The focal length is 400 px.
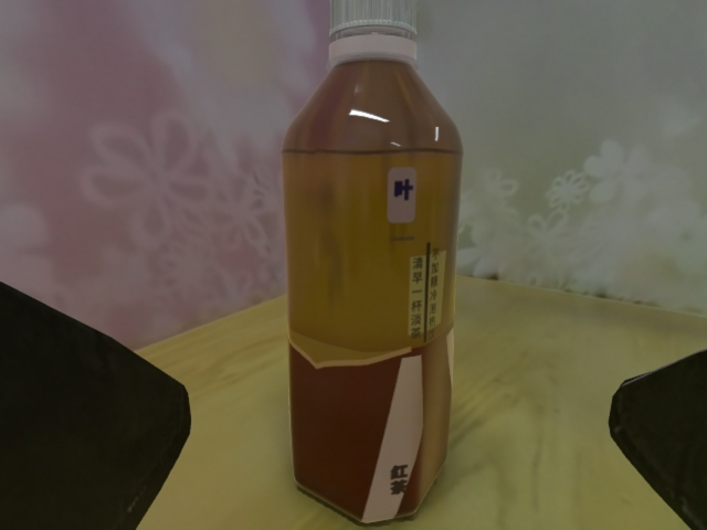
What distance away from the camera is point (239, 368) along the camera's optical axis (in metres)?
0.258

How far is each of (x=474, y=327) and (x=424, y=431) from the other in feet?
0.629

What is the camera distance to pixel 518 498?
6.27 inches

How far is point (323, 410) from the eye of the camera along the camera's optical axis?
142 millimetres

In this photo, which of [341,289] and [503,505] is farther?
[503,505]

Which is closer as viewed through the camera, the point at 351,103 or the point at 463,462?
the point at 351,103

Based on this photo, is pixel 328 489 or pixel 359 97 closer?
pixel 359 97

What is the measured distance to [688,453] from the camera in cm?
6.2

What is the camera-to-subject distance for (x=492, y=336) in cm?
30.4

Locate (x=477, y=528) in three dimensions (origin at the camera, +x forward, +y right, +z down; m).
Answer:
(0.146, 0.046, 0.097)

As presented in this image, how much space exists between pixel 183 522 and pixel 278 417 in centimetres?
6.7

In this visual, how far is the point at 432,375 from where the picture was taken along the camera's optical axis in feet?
0.462

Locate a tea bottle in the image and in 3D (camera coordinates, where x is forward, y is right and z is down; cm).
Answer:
(373,366), at (12.9, 0.7, 3.3)

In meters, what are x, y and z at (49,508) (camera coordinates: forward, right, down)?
(0.046, -0.035, 0.028)

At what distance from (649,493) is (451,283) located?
4.85 inches

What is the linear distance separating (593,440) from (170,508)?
0.629ft

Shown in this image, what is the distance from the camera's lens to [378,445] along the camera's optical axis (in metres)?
0.137

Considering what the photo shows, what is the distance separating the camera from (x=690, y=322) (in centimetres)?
32.8
